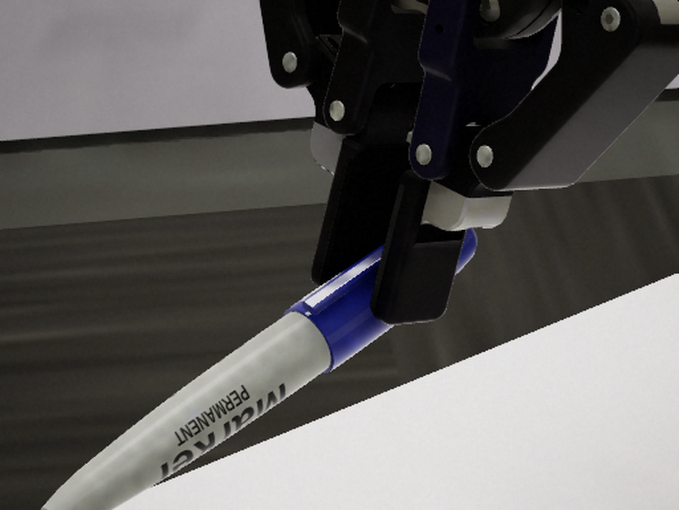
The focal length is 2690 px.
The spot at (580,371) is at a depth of 866 millimeters.
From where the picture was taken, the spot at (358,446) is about 834 millimeters away.
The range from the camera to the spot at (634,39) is 581 millimeters.
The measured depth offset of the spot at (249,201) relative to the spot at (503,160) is 1615 millimeters.
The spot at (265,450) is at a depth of 834 millimeters.
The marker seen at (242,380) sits 627 millimeters from the camera.
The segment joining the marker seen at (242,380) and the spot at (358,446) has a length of 211 millimeters.
